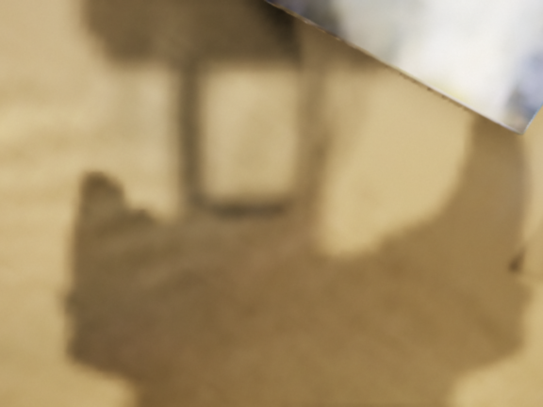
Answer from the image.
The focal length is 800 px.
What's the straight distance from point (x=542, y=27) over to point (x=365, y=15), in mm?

It comes to 37 mm.

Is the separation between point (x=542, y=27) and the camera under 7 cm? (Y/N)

N

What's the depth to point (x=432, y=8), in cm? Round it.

It's about 16 cm away.

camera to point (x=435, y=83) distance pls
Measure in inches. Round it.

Looks like 7 in.

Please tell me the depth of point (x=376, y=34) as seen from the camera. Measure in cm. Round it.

I'd say 16 cm.

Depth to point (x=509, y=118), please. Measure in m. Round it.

0.17 m or so.

